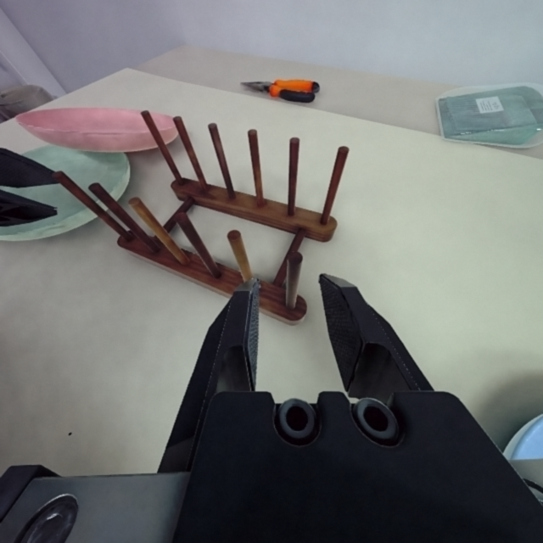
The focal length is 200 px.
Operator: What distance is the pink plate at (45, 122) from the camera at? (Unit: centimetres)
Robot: About 27.9 centimeters.
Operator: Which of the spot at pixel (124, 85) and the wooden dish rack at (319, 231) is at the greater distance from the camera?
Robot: The spot at pixel (124, 85).
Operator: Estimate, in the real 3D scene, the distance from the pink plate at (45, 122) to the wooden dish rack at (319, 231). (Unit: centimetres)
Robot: About 41.5 centimeters.
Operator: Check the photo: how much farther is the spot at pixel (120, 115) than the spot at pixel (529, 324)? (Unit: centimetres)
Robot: About 17.5 centimeters.
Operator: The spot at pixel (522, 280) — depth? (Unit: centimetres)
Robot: About 19.1 centimeters.
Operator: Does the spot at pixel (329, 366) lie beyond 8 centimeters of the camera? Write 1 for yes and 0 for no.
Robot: 1
